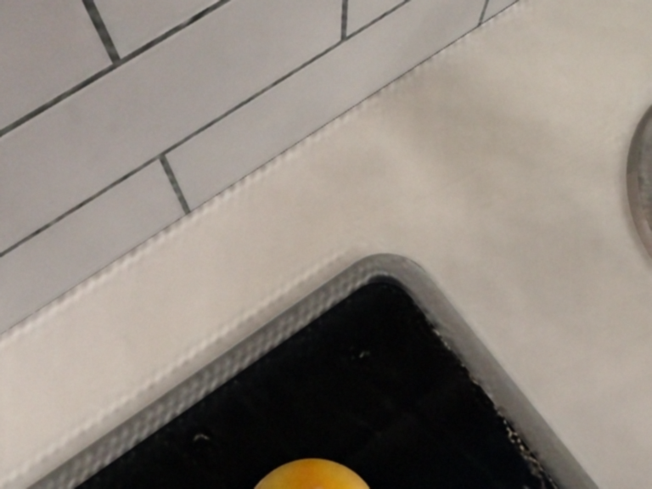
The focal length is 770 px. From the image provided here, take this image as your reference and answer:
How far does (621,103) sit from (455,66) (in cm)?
4.7

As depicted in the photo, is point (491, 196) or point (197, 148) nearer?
point (197, 148)

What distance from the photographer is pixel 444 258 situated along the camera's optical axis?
0.199 meters

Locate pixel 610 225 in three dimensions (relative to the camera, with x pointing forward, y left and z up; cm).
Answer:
(20.2, -7.5, 0.5)

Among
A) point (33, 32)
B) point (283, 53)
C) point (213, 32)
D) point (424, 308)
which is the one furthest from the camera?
point (424, 308)

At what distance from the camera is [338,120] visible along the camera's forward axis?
211 millimetres

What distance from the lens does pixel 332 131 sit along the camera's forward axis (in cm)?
21.0

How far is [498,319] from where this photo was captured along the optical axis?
0.194 m

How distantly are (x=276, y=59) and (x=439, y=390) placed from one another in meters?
0.086

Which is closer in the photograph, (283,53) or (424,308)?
(283,53)

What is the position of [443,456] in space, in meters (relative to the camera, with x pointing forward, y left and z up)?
(0.179, -0.028, -0.050)

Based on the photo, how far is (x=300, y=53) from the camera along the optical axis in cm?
17.0

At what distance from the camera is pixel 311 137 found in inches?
8.26

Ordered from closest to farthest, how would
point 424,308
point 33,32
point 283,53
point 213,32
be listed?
point 33,32, point 213,32, point 283,53, point 424,308

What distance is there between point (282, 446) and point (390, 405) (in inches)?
1.08

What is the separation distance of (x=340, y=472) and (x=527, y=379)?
0.189ft

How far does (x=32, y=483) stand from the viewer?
180 mm

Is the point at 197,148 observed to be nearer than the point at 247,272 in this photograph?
Yes

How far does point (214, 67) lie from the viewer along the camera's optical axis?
15.3 cm

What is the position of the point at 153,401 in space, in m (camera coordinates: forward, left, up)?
(0.185, 0.042, -0.038)

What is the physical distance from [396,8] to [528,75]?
0.055 metres

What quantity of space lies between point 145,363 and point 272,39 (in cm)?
8.6

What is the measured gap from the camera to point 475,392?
0.184m
